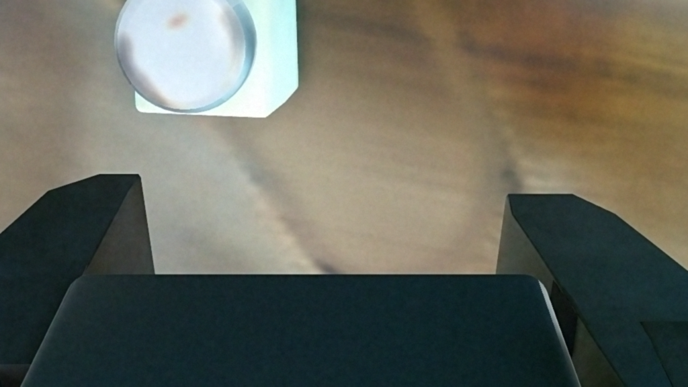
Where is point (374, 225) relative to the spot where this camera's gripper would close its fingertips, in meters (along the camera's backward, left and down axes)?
(-0.120, -0.012, 0.002)

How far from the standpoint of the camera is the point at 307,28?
22.7cm

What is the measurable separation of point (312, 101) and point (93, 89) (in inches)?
2.44

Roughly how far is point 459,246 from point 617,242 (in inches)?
5.69

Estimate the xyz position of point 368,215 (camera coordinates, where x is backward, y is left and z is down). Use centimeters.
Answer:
(-24.1, -0.7, 0.6)

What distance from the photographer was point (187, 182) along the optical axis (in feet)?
0.784

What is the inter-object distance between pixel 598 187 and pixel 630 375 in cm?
17.0

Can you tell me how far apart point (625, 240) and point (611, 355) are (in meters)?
0.026

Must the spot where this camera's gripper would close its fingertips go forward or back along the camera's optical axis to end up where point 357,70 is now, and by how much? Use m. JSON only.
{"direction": "forward", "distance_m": 0.108}

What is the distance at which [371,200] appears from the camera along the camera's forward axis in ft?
0.788

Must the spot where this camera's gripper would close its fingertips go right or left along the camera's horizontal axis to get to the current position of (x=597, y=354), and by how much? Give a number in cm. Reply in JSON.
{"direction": "right", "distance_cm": 2.8}

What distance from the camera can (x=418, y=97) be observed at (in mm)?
232

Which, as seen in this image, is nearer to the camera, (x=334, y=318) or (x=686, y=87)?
(x=334, y=318)

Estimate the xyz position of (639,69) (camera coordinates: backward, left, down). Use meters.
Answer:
(-0.229, -0.083, -0.035)

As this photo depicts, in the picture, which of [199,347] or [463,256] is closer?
[199,347]

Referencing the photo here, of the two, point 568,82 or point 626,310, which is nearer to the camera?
point 626,310

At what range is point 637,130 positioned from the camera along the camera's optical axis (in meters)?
0.234

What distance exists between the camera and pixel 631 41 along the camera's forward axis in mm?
227

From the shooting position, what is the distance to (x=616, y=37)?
0.745ft

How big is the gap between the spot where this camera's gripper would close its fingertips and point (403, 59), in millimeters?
118

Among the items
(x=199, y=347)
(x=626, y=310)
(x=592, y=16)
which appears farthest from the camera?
(x=592, y=16)

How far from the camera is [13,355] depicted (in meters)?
0.079

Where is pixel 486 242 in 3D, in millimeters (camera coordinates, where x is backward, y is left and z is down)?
(-243, -42, 15)

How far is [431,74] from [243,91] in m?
0.074

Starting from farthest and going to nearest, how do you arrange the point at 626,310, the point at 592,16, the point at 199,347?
the point at 592,16
the point at 626,310
the point at 199,347

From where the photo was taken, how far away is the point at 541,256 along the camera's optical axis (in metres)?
0.096

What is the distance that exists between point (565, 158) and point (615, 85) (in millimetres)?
24
